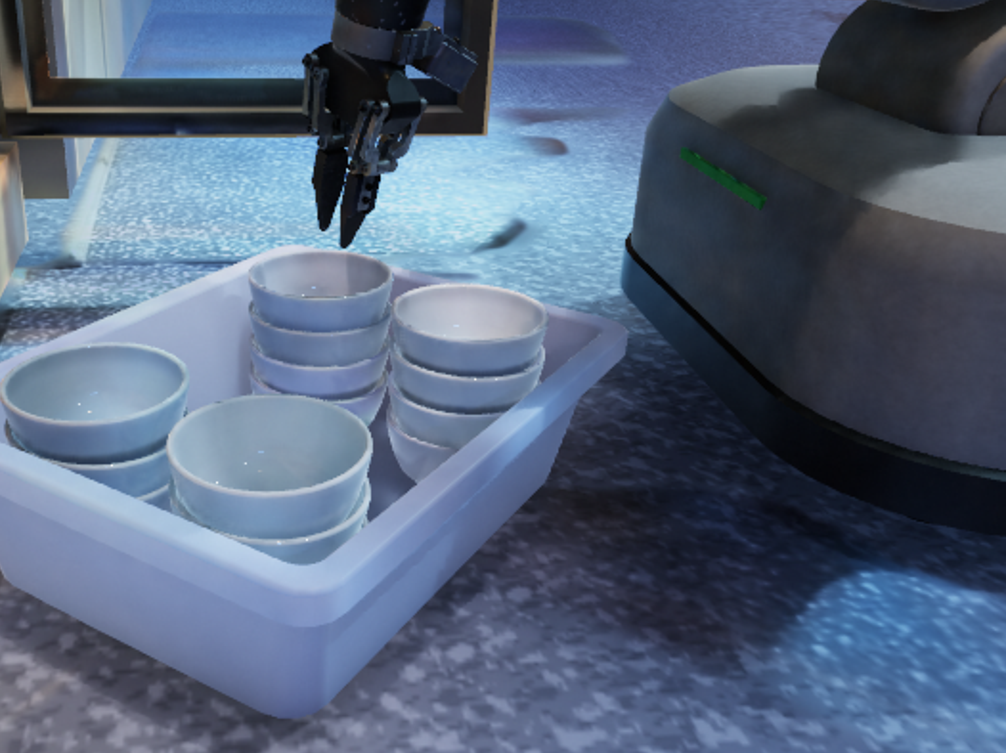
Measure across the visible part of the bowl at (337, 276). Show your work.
Physical size ~ 10.5 cm
Edge pixels: (250, 291), (390, 291)
Size in pixels = 390 - 250 = 140 px
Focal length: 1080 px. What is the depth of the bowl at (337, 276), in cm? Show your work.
Depth = focal length * physical size / size in pixels = 1080 * 10.5 / 140 = 81.0 cm
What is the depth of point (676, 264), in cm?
95.6
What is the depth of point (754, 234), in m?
0.809
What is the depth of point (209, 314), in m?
0.849
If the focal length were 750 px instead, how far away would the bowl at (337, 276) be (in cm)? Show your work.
Depth = focal length * physical size / size in pixels = 750 * 10.5 / 140 = 56.2 cm
